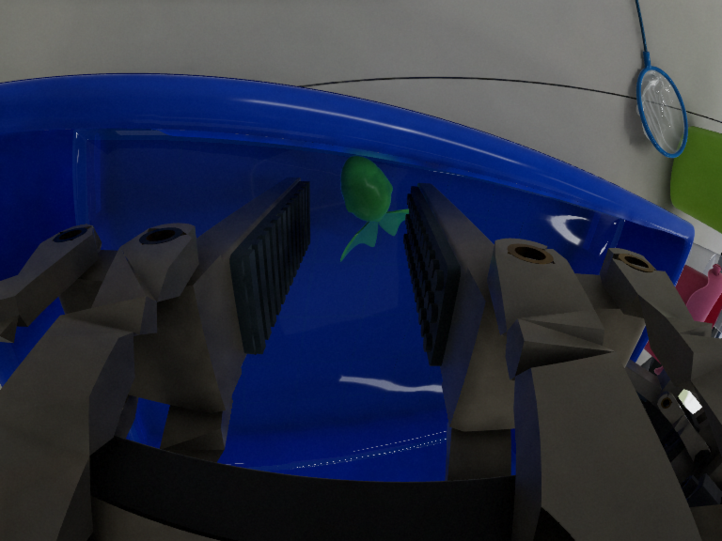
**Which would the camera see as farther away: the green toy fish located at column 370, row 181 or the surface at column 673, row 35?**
The surface at column 673, row 35

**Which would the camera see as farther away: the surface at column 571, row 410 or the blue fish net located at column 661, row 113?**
The blue fish net located at column 661, row 113

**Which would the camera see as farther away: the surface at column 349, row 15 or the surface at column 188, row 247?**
The surface at column 349, row 15

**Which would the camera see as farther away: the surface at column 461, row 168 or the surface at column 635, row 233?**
The surface at column 635, row 233

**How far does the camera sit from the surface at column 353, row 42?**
Roughly 121 mm

